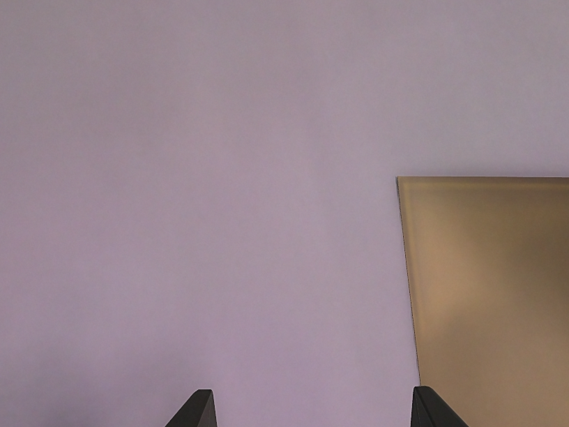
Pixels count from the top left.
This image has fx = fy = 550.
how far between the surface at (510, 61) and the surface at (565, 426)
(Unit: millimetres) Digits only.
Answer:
173
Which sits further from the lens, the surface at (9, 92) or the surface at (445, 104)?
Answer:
surface at (445, 104)
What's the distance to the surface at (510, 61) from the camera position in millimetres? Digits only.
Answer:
280
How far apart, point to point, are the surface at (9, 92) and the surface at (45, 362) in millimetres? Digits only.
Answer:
95
